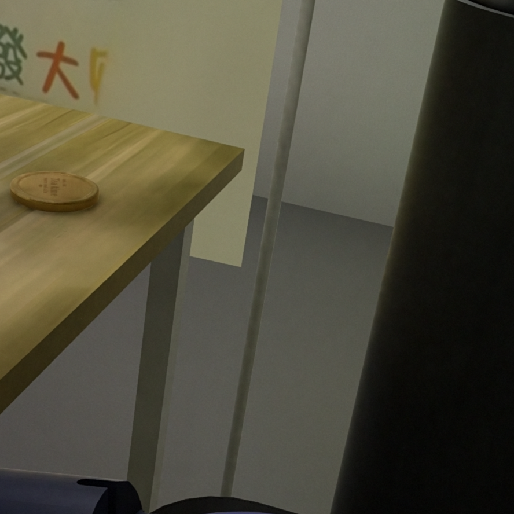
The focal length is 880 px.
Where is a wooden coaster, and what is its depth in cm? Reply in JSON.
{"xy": [71, 198], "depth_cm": 73.9}
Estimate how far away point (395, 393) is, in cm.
46.5
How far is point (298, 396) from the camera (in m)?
1.861
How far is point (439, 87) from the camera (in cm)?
42.6
